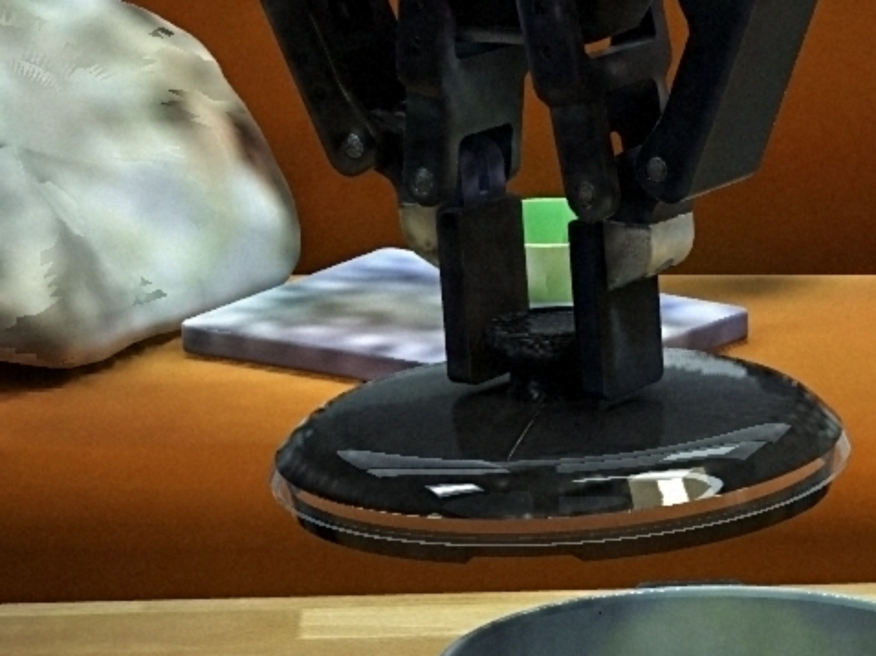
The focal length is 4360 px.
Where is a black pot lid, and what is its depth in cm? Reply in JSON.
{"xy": [541, 455], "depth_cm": 87.7}
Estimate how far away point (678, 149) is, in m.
0.870
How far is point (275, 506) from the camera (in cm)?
270.7
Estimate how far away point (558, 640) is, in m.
1.003
